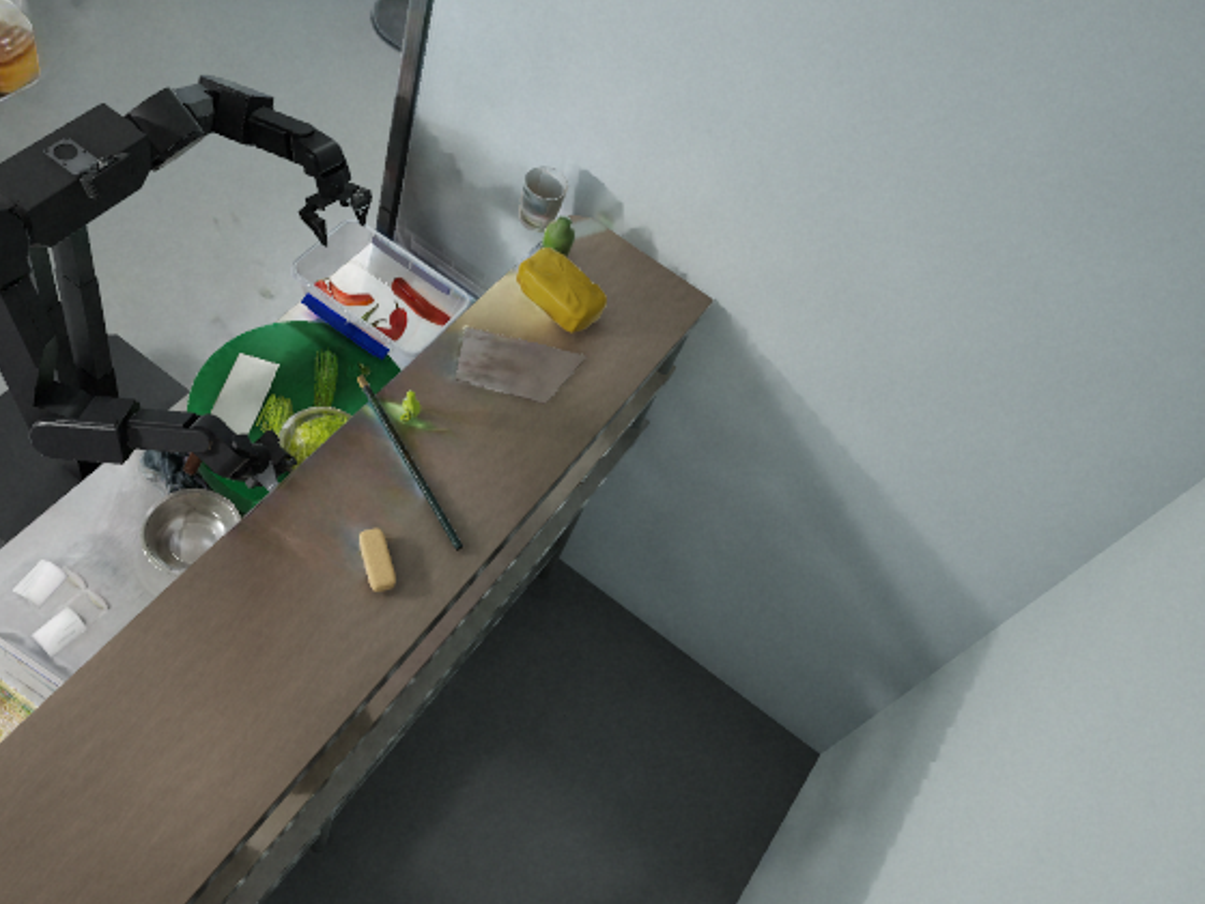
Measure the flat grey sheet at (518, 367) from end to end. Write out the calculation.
Physical size ≈ 19.6 cm
Edge pixels: (460, 352), (565, 380)
Size in pixels = sqrt((565 - 460)^2 + (380 - 352)^2) = 109 px
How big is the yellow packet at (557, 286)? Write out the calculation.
Physical size ≈ 17.2 cm
Edge pixels: (526, 258), (594, 320)
Size in pixels = sqrt((594 - 526)^2 + (320 - 258)^2) = 92 px
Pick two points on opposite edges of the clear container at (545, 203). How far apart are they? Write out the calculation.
Physical size ≈ 12.7 cm
Edge pixels: (534, 232), (550, 168)
Size in pixels = sqrt((550 - 534)^2 + (232 - 168)^2) = 66 px
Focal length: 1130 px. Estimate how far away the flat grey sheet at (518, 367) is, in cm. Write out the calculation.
Distance = focal length * physical size / size in pixels = 1130 * 19.6 / 109 = 203.2 cm
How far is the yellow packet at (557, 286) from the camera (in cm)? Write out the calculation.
Distance = focal length * physical size / size in pixels = 1130 * 17.2 / 92 = 211.3 cm
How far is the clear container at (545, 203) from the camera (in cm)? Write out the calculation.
Distance = focal length * physical size / size in pixels = 1130 * 12.7 / 66 = 217.4 cm
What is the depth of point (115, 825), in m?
1.489
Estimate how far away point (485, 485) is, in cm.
188.8
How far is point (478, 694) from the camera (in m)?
2.968
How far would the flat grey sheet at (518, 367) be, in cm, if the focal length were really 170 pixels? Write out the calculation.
Distance = focal length * physical size / size in pixels = 170 * 19.6 / 109 = 30.6 cm
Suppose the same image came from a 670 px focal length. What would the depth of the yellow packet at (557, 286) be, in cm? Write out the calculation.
Distance = focal length * physical size / size in pixels = 670 * 17.2 / 92 = 125.3 cm
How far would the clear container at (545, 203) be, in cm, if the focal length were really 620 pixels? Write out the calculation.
Distance = focal length * physical size / size in pixels = 620 * 12.7 / 66 = 119.3 cm
